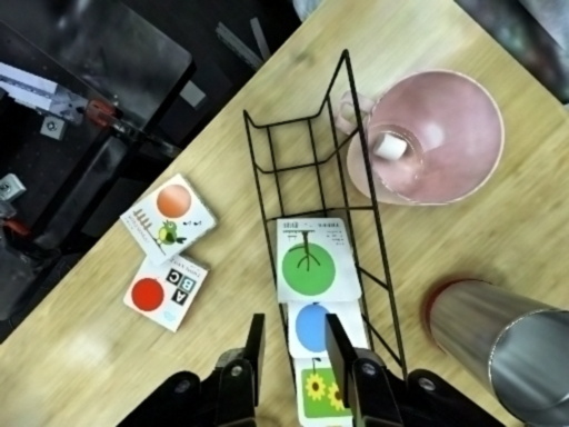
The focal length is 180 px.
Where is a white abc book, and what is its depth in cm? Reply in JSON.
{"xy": [169, 289], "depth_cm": 25.1}
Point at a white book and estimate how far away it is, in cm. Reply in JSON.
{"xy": [315, 277], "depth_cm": 19.4}
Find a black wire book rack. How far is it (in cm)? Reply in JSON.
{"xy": [402, 361], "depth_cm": 14.5}
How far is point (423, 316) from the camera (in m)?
0.25
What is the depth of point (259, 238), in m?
0.26
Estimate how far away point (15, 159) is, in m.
0.30
